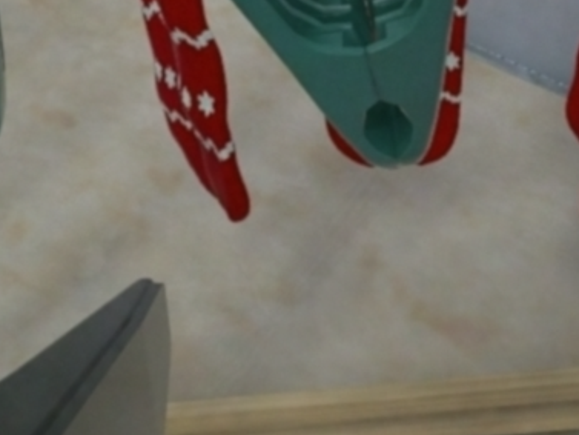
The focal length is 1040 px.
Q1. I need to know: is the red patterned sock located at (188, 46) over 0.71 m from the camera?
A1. no

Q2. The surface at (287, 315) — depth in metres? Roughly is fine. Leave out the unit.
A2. 0.62

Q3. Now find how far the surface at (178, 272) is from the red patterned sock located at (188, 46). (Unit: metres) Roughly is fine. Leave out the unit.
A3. 0.20

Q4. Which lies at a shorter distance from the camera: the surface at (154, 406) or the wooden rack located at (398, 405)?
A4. surface at (154, 406)

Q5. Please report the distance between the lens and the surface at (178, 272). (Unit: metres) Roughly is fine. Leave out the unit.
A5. 0.65

